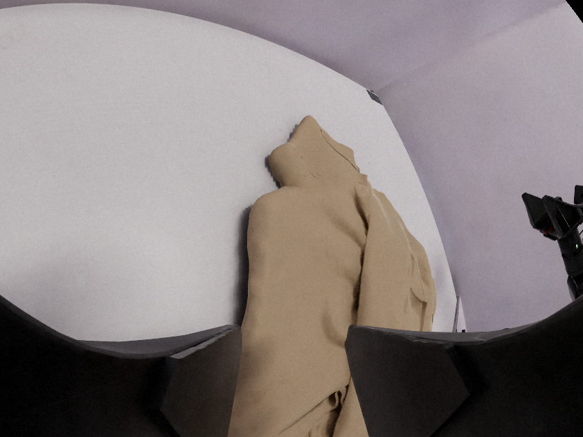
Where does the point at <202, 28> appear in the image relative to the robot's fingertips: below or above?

Above.

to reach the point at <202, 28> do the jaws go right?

No.

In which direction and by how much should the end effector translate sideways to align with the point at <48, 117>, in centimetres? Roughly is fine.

14 cm to the left.

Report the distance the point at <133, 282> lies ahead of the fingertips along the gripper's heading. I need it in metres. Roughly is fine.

0.03 m.

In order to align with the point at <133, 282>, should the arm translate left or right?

Left.

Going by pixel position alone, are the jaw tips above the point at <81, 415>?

Yes.

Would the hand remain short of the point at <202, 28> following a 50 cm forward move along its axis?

No.

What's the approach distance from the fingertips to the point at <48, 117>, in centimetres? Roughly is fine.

5 cm.

